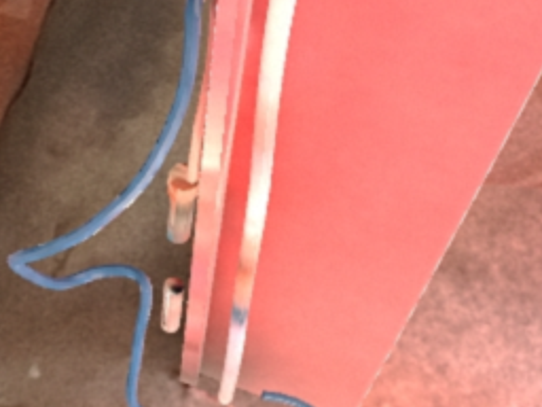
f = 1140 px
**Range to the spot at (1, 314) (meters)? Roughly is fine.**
I'd say 1.6 m.

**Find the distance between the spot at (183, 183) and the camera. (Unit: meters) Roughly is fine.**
Roughly 1.0 m from the viewpoint.

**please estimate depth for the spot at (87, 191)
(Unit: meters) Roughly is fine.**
Close to 1.7 m.

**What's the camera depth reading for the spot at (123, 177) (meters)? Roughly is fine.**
The camera is 1.7 m from the spot at (123, 177).

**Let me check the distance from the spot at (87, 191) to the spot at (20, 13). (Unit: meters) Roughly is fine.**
0.4 m

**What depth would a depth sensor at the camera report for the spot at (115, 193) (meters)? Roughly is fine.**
1.6 m, roughly.

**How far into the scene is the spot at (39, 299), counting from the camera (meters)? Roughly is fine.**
Roughly 1.6 m from the viewpoint.

